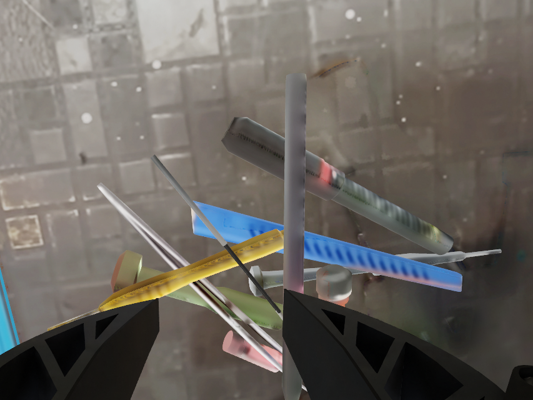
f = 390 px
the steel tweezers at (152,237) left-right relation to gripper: left
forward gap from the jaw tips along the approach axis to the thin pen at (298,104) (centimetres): 5.0
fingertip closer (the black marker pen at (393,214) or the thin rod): thin rod
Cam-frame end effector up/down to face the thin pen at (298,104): up
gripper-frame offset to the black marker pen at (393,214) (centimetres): right 7.9 / up 1.6 / forward 6.0
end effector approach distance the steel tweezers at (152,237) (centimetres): 6.0
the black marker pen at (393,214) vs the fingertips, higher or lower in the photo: higher
